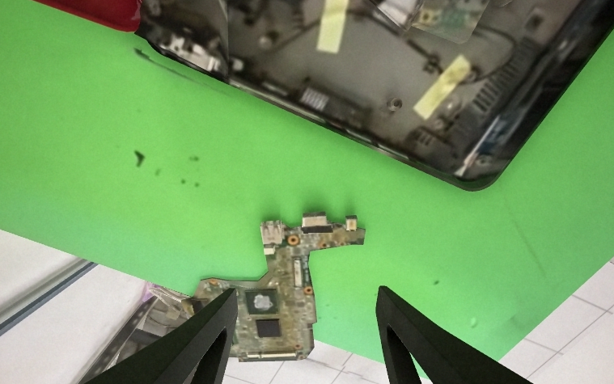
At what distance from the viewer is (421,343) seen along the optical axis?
68 mm

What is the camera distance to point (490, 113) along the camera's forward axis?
0.13 metres

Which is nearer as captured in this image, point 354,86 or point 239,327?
point 354,86

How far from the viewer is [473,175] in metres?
0.14

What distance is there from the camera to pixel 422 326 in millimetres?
72

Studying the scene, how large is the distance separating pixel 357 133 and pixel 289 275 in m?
0.10

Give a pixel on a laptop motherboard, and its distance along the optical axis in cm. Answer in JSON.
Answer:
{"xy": [288, 285], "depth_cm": 17.8}

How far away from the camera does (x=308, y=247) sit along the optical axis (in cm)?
16.7

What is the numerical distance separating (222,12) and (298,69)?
4.1 cm

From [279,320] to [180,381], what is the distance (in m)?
0.14

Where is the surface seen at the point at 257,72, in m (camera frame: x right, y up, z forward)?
(-0.025, 0.061, 0.128)

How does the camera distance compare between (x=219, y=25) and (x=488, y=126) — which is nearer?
(x=219, y=25)

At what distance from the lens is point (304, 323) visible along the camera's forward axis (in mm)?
191

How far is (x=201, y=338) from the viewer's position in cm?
7.4

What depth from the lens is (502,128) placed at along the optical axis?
0.13 meters

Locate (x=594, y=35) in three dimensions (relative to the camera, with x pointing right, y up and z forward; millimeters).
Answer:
(129, 70, 113)

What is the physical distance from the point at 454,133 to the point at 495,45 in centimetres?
4.3

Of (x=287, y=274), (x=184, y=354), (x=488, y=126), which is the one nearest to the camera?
(x=184, y=354)
